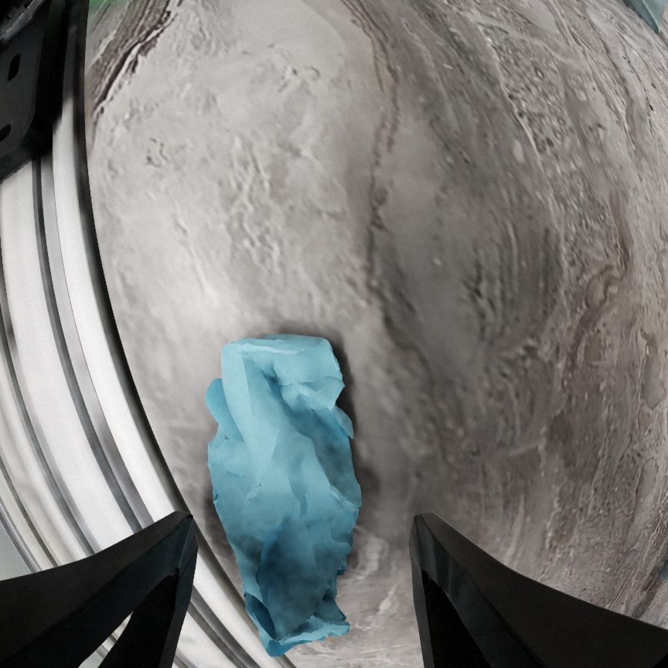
Pixel (96,76) is located 6.3 inches from the end effector's fingertips.
The left/right gap between the gripper fingers and pixel (584,175) measures 3.7 inches to the right.
The forward distance from the fingertips along the approach axis to pixel (584,175) is 1.1 inches.
The TCP, moving up or down in the tool frame to center on pixel (584,175), needs to go 3.9 inches up.
